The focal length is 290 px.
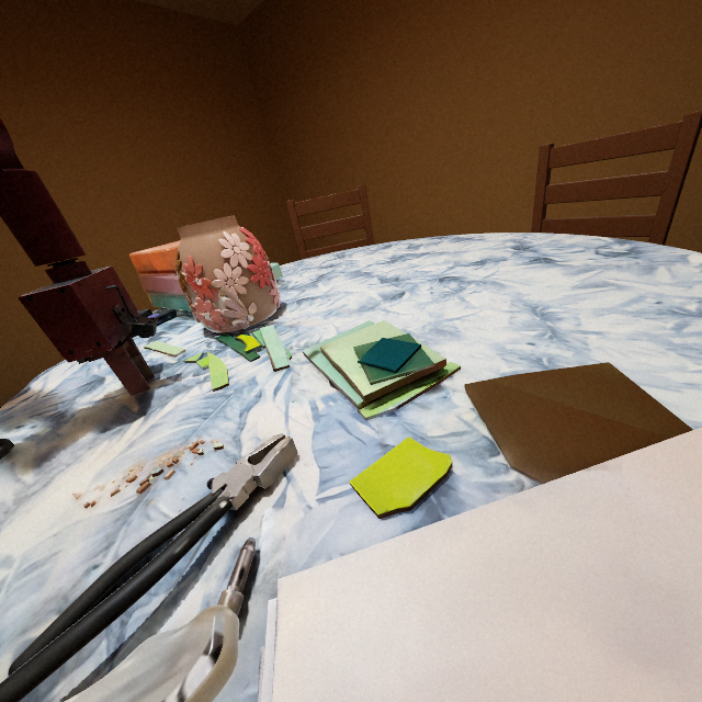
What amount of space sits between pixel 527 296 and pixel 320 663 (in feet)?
1.536

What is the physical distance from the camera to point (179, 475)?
25.9 cm

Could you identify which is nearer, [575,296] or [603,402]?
[603,402]

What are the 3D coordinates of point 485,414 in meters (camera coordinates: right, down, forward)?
(0.113, 0.053, 0.248)

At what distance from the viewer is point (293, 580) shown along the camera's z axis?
157 millimetres

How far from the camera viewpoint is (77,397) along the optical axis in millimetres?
431

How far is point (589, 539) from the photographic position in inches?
5.84

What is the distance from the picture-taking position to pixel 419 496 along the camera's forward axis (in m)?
0.194

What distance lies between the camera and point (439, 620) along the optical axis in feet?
0.434

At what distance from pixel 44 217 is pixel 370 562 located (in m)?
0.431

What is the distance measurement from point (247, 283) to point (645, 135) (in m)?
1.224

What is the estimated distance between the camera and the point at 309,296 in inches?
25.41

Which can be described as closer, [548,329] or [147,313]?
[548,329]

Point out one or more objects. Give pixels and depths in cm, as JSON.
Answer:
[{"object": "yellow-green tile", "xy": [407, 464], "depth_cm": 21.7}, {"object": "round flowered container", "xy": [208, 253], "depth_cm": 47.3}, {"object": "green long curved strip", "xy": [216, 375], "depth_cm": 39.4}, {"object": "dark teal square tile", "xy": [386, 348], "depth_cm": 32.5}, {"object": "black handled silver pliers", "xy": [222, 495], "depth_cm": 20.7}, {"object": "large pale green tile", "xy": [346, 364], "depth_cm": 32.5}]

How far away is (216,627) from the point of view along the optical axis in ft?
0.459

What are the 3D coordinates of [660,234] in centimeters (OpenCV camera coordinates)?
(97.0, -36.6, 92.1)

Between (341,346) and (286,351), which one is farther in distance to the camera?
(286,351)

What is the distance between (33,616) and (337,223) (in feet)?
5.251
